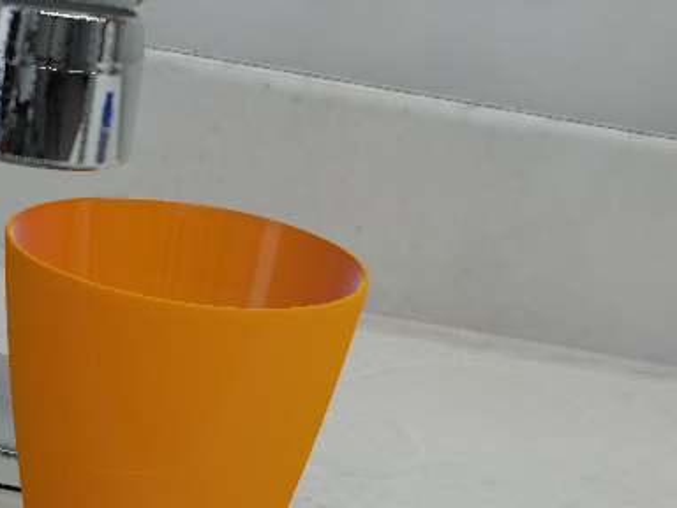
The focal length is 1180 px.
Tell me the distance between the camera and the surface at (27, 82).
~12.3cm
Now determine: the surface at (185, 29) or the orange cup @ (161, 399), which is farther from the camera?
The surface at (185, 29)
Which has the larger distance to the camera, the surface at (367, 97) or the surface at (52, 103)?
The surface at (367, 97)
